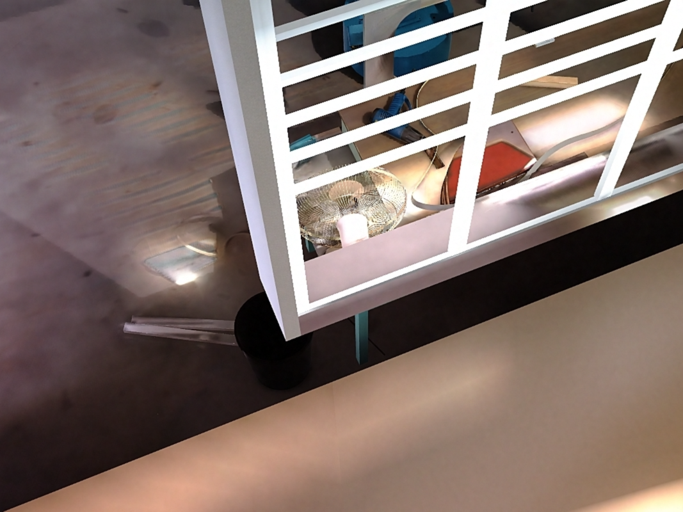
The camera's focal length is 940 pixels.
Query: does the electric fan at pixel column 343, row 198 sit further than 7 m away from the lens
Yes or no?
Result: no
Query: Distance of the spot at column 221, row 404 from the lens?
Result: The camera's distance to the spot at column 221, row 404 comes out to 4.03 m.
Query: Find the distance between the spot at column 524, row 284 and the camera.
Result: From where the picture was taken, the spot at column 524, row 284 is about 4.27 m away.
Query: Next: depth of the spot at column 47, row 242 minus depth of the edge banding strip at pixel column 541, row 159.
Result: The spot at column 47, row 242 is farther from the camera than the edge banding strip at pixel column 541, row 159 by 0.95 m.
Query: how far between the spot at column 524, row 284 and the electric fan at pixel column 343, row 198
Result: The distance separating the spot at column 524, row 284 and the electric fan at pixel column 343, row 198 is roughly 1.33 m.
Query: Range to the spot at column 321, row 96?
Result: From the lens, the spot at column 321, row 96 is about 4.81 m away.
